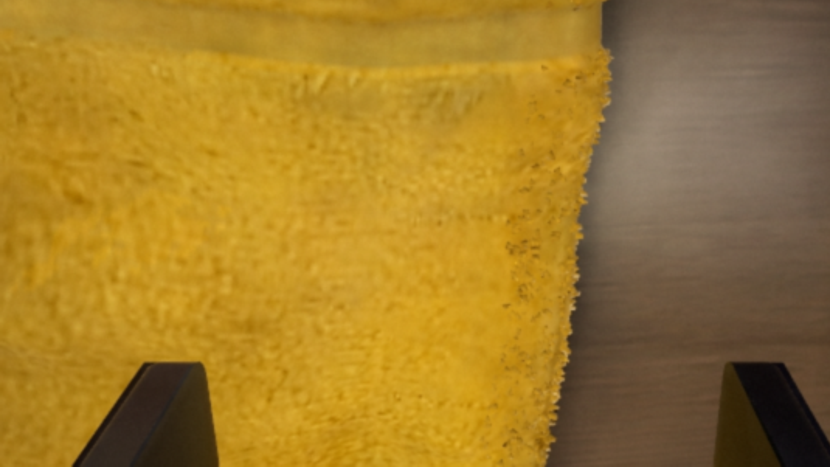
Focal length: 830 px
Point x=455, y=121 sideways from the fingers: how far (cm)? Answer in JSON. Use signs: + is right.

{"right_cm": -0.4}

Need to know: does aligning with point x=24, y=137 require a leftward move of the jaws? Answer in JSON.

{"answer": true}

Where does point x=455, y=121 lie vertically with respect to the gripper's line of approach, according to the wrist camera (cm)? Answer in JSON. Count down as positive.

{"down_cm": -2.7}

Need the left-right offset of point x=618, y=460 wrt the fingertips. Give it in cm. Answer in JSON. Count right as positive.

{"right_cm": 3.7}

Which way, up or down in its own camera frame, should the end effector shift to point directly at point x=24, y=137? Answer in JSON.

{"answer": "up"}

Is point x=24, y=137 still farther away than 9 cm along the line the tool tip is pointing? Answer in JSON.

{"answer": false}

